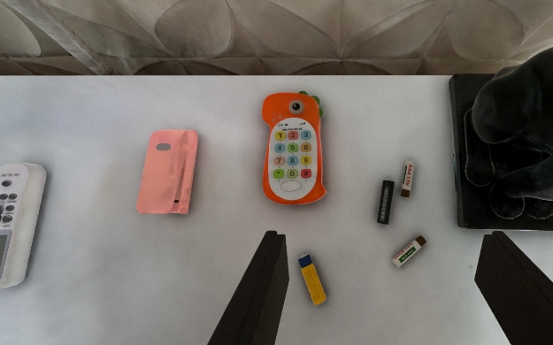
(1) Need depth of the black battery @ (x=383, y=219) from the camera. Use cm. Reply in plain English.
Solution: In camera coordinates, the black battery @ (x=383, y=219) has a depth of 27.6 cm.
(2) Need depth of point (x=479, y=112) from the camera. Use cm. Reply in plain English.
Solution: In camera coordinates, point (x=479, y=112) has a depth of 21.6 cm.
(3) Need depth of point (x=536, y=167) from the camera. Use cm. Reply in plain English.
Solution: In camera coordinates, point (x=536, y=167) has a depth of 16.9 cm.
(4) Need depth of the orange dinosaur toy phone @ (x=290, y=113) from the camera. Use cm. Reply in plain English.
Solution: In camera coordinates, the orange dinosaur toy phone @ (x=290, y=113) has a depth of 30.7 cm.
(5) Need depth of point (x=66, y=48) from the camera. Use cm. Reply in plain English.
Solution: In camera coordinates, point (x=66, y=48) has a depth of 39.0 cm.
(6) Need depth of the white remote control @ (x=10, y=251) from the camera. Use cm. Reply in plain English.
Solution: In camera coordinates, the white remote control @ (x=10, y=251) has a depth of 37.1 cm.
